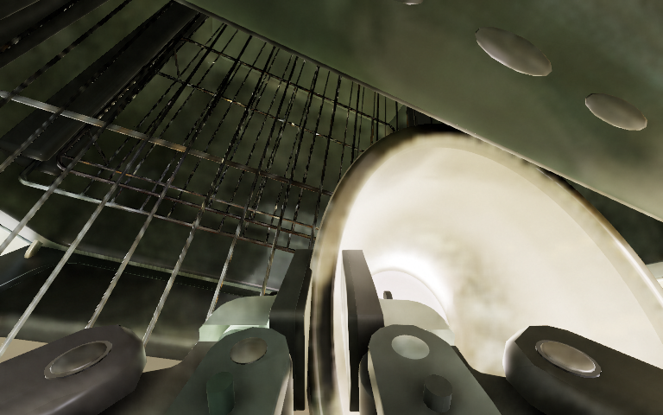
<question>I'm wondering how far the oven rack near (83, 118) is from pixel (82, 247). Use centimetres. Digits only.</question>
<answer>27.0</answer>
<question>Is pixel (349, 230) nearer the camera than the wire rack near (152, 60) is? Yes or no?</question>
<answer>yes</answer>
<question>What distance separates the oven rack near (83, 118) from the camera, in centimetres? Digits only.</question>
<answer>17.3</answer>
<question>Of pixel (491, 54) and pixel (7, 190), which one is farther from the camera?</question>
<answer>pixel (7, 190)</answer>
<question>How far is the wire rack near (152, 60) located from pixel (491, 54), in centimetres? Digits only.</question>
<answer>35.6</answer>
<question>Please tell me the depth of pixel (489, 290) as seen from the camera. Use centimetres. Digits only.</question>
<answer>17.2</answer>
